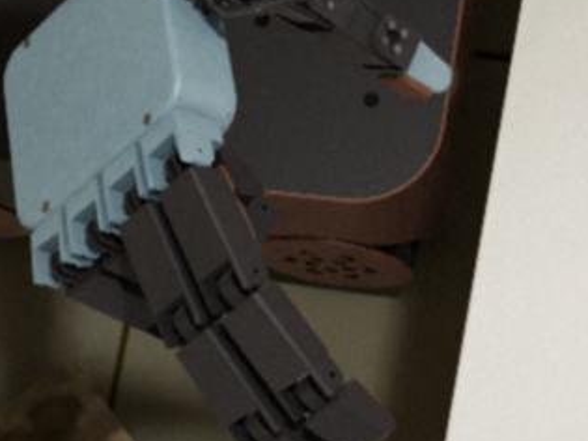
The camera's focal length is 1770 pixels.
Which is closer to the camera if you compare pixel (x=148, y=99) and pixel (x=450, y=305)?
pixel (x=148, y=99)
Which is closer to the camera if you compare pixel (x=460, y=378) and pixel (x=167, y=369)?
pixel (x=460, y=378)
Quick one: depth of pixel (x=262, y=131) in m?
1.37 meters
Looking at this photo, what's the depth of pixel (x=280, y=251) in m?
1.51 meters
